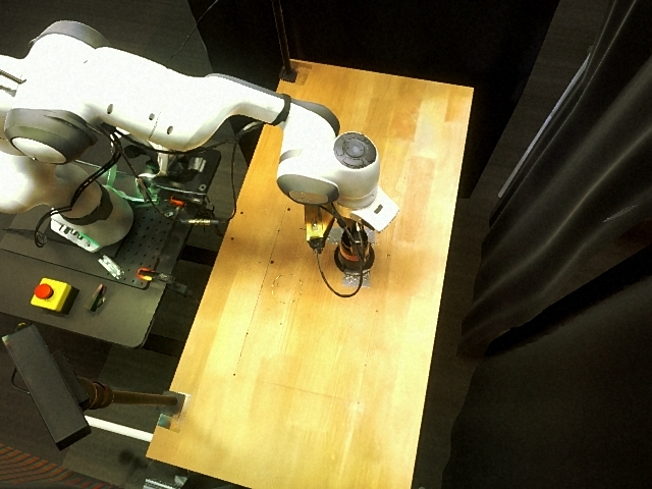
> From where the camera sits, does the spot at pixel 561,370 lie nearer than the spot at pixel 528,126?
Yes
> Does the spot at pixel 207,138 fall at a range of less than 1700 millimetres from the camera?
Yes
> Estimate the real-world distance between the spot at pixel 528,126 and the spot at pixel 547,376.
1640 millimetres
